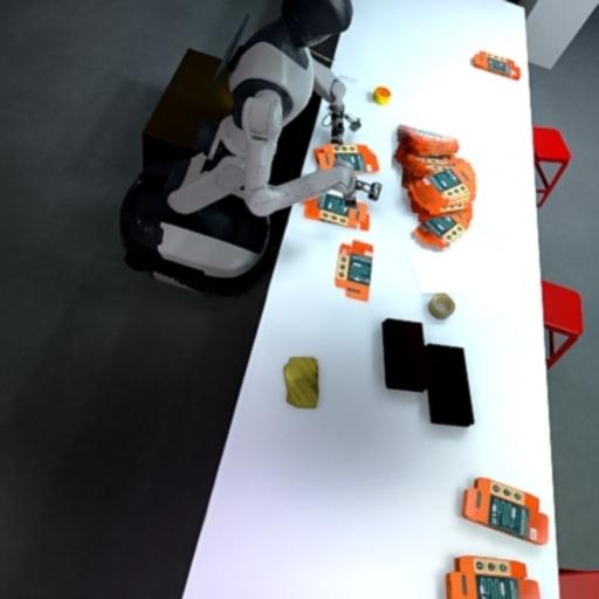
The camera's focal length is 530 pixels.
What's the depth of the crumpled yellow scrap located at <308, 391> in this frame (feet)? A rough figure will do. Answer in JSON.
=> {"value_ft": 6}
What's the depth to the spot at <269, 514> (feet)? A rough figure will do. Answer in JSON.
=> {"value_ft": 6}
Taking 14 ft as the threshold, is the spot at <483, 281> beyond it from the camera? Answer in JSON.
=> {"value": false}
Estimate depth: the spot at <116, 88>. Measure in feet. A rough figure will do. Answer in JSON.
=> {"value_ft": 11}
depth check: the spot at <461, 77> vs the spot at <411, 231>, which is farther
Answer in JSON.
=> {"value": "spot at <461, 77>"}
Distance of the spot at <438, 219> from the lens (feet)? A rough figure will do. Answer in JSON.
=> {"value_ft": 8}
